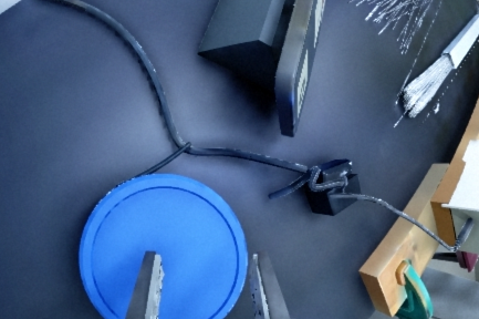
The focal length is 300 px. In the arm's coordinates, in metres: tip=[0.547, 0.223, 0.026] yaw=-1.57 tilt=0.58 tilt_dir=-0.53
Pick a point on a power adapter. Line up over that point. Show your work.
Power adapter: pixel (320, 202)
Where the gripper would land: (186, 249)
Gap right in the picture ≈ 0.105 m
Gap up in the picture ≈ 0.021 m
Picture right, in the arm's axes = (cos(yaw), sin(yaw)) = (cos(-1.57), sin(-1.57)) = (0.001, -1.000)
Picture up, in the arm's axes = (-sin(yaw), cos(yaw)) = (1.000, 0.001)
Move = gap right × picture right + gap up × picture up = 0.105 × (0.001, -1.000) + 0.021 × (1.000, 0.001) = (0.021, -0.105) m
Target = tip + move = (0.547, 0.223) + (0.021, -0.105) = (0.568, 0.118) m
Length of the move = √(0.021² + (-0.105)²) = 0.107 m
Lined up already (within 0.02 m)? 0.107 ≥ 0.02, so no
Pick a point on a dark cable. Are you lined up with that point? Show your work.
Dark cable: pixel (167, 119)
Where the gripper would land: (186, 249)
Gap right in the picture ≈ -0.004 m
Gap up in the picture ≈ 0.074 m
Picture right, in the arm's axes = (cos(yaw), sin(yaw)) = (cos(-1.57), sin(-1.57)) = (0.001, -1.000)
Picture up, in the arm's axes = (-sin(yaw), cos(yaw)) = (1.000, 0.001)
Move = gap right × picture right + gap up × picture up = -0.004 × (0.001, -1.000) + 0.074 × (1.000, 0.001) = (0.074, 0.004) m
Target = tip + move = (0.547, 0.223) + (0.074, 0.004) = (0.621, 0.227) m
Length of the move = √(0.074² + 0.004²) = 0.074 m
Lined up (within 0.02 m)? 0.074 ≥ 0.02, so no
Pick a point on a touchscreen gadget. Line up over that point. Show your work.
Touchscreen gadget: pixel (308, 16)
Where the gripper would land: (186, 249)
Gap right in the picture ≈ 0.052 m
Gap up in the picture ≈ 0.122 m
Picture right, in the arm's axes = (cos(yaw), sin(yaw)) = (cos(-1.57), sin(-1.57)) = (0.001, -1.000)
Picture up, in the arm's axes = (-sin(yaw), cos(yaw)) = (1.000, 0.001)
Move = gap right × picture right + gap up × picture up = 0.052 × (0.001, -1.000) + 0.122 × (1.000, 0.001) = (0.122, -0.052) m
Target = tip + move = (0.547, 0.223) + (0.122, -0.052) = (0.669, 0.171) m
Length of the move = √(0.122² + (-0.052)²) = 0.133 m
Lined up already (within 0.02 m)? 0.133 ≥ 0.02, so no
